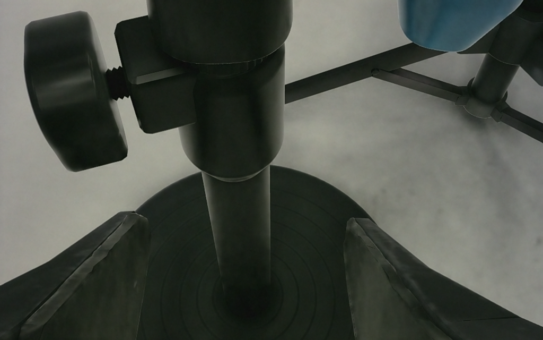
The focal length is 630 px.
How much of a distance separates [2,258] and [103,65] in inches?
6.49

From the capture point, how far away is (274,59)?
0.106m

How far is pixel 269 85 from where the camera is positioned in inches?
4.26

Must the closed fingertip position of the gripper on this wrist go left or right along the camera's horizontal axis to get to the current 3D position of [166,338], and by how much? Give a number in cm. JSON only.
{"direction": "left", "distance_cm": 2.9}

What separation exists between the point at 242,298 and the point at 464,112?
143 millimetres

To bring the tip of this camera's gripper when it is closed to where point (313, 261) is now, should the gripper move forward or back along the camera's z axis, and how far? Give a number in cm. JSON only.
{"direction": "forward", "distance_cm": 7.8}

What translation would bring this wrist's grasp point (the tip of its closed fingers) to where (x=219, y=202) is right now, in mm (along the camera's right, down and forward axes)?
(-6, -2, 0)

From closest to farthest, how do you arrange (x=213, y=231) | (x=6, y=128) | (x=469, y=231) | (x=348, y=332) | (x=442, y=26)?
(x=442, y=26) → (x=213, y=231) → (x=348, y=332) → (x=469, y=231) → (x=6, y=128)

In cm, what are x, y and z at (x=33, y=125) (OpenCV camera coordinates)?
(-10.5, -2.0, 27.7)

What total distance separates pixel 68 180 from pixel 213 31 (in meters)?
0.189

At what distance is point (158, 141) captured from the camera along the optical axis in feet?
0.894

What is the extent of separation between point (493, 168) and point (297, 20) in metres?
0.117

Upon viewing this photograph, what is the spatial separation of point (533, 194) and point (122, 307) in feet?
0.633

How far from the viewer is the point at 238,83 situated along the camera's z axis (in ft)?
0.341

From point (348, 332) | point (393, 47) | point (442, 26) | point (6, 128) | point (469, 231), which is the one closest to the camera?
point (442, 26)

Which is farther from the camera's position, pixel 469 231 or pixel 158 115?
pixel 469 231

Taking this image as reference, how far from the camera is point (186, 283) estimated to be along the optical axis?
21.8 cm

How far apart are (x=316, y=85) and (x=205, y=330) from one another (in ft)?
0.347

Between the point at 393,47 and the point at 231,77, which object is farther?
the point at 393,47

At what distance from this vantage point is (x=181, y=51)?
9.6cm

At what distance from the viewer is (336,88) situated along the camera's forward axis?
28.6 centimetres

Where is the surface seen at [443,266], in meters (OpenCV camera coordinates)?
(0.067, 0.038, 0.244)

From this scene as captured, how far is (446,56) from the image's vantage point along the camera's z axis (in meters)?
0.295

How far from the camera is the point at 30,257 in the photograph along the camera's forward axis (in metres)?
0.246

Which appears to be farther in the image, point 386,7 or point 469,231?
point 386,7

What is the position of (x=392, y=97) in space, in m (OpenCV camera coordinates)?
(0.055, -0.033, 0.284)

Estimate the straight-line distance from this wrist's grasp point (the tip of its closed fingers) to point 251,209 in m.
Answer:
0.003
